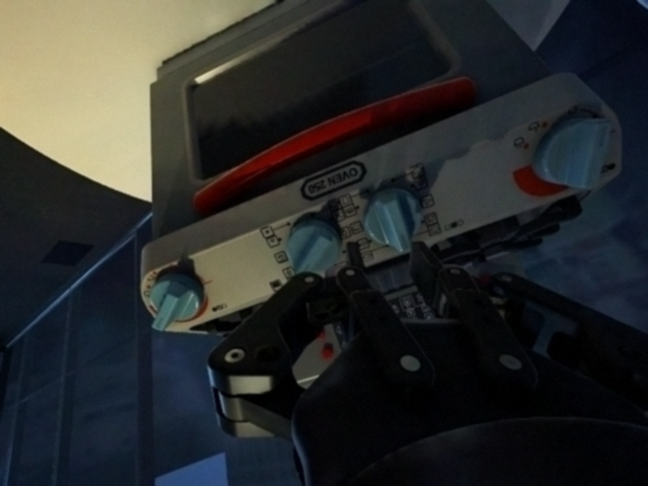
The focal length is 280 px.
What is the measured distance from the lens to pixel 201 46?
0.377 metres

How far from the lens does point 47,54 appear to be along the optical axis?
0.345 m

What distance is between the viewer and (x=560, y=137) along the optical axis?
17.1 centimetres

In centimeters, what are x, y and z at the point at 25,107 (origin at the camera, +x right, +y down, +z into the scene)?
(-42.1, -19.1, 39.2)

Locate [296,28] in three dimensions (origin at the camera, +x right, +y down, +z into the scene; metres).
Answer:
(-0.032, -0.246, 0.320)

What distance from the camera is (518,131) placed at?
17.8 cm

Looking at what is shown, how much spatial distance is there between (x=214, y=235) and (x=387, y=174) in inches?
5.38

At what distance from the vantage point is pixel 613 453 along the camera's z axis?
0.032m

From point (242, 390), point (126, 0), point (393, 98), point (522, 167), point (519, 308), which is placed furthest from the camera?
point (126, 0)

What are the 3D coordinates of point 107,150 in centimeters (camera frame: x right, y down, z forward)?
(-37.7, -16.2, 48.5)

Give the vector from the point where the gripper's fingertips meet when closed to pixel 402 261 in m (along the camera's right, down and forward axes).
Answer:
(0.028, 0.007, 0.054)

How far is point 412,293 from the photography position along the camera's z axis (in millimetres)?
373

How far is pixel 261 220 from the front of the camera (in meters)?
0.207

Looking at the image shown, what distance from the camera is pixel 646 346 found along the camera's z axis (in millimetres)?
79

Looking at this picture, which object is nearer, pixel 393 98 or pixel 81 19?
pixel 393 98

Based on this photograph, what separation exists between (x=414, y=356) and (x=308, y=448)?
0.033 metres

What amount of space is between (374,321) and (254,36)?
37.9cm

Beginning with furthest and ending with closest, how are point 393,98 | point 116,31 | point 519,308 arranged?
point 116,31, point 393,98, point 519,308

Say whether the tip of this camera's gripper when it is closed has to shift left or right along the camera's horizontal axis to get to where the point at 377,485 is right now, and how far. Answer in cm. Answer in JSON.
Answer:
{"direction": "left", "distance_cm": 2.8}

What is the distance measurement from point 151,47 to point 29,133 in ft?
0.807

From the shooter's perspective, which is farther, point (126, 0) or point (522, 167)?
point (126, 0)

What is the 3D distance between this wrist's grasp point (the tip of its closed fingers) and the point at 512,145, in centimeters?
11.4

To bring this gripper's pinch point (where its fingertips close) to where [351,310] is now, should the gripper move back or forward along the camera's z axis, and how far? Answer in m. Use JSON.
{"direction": "back", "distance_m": 0.068}

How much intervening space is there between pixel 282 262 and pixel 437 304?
12.3 centimetres

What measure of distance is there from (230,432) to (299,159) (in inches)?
7.66

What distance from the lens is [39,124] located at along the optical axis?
1.368 ft

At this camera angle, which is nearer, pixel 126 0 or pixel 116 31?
pixel 126 0
